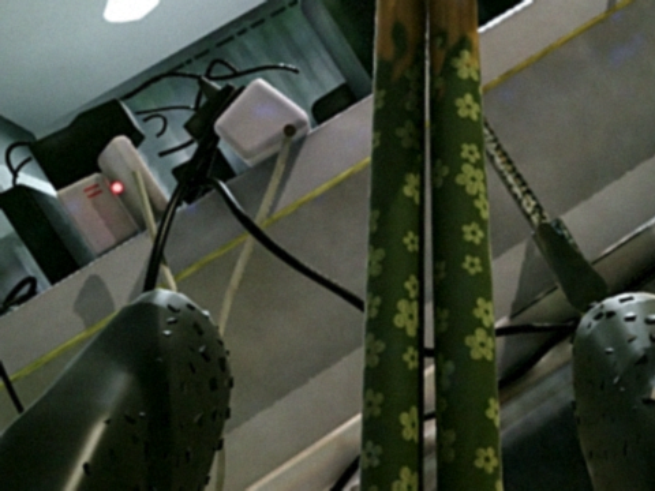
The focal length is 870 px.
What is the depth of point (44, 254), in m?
0.67
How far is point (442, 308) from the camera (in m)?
0.11
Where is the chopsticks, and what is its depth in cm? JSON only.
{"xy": [455, 108], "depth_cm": 12.1}
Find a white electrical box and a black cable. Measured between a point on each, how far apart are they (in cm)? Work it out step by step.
White electrical box: at (261, 102), depth ~ 64.2 cm
Black cable: at (284, 255), depth ~ 59.6 cm
Offset across the image ~ 11.5 cm
Depth offset = 64.2 - 59.6 = 4.6 cm
Distance = sqrt(offset across the image**2 + depth offset**2) = sqrt(11.5**2 + 4.6**2) = 12.4 cm
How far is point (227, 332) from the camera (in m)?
0.70
